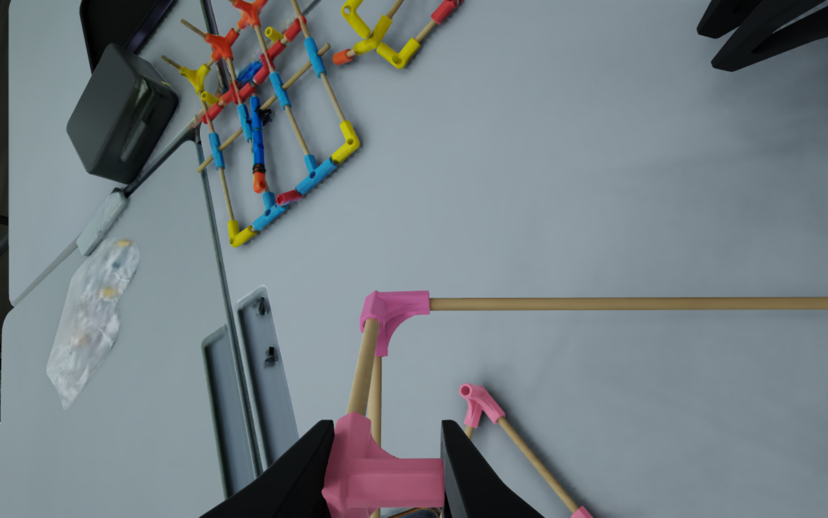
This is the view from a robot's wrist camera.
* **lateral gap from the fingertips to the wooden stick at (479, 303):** 30 mm right
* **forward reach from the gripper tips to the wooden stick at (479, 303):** 83 mm
